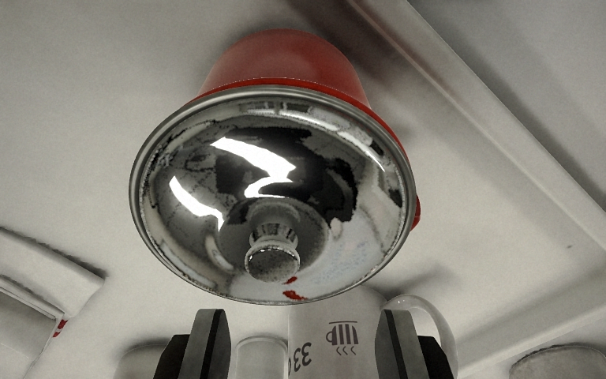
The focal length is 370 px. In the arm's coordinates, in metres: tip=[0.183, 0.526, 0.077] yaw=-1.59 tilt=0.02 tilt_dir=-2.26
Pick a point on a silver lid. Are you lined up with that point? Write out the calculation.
Silver lid: pixel (304, 224)
Spot straight below the gripper: (300, 259)
Gap right in the picture ≈ 0.001 m
Gap up in the picture ≈ 0.015 m
Picture right, in the arm's axes = (cos(yaw), sin(yaw)) = (cos(-1.59), sin(-1.59)) = (-0.019, -1.000)
Picture up, in the arm's axes = (-sin(yaw), cos(yaw)) = (1.000, -0.019)
Move = gap right × picture right + gap up × picture up = 0.001 × (-0.019, -1.000) + 0.015 × (1.000, -0.019) = (0.015, -0.001) m
Target = tip + move = (0.183, 0.526) + (0.015, -0.001) = (0.198, 0.525) m
Distance to move = √(0.015² + (-0.001)²) = 0.015 m
Lined up (within 0.02 m)? 0.015 < 0.02, so yes
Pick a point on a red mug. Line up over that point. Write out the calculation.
Red mug: pixel (298, 54)
Spot straight below the gripper: (300, 259)
Gap right in the picture ≈ -0.001 m
Gap up in the picture ≈ 0.049 m
Picture right, in the arm's axes = (cos(yaw), sin(yaw)) = (cos(-1.59), sin(-1.59)) = (-0.019, -1.000)
Picture up, in the arm's axes = (-sin(yaw), cos(yaw)) = (1.000, -0.019)
Move = gap right × picture right + gap up × picture up = -0.001 × (-0.019, -1.000) + 0.049 × (1.000, -0.019) = (0.049, 0.000) m
Target = tip + move = (0.183, 0.526) + (0.049, 0.000) = (0.232, 0.526) m
Distance to move = √(0.049² + 0.000²) = 0.049 m
Lined up to begin with (within 0.02 m)? 0.049 ≥ 0.02, so no
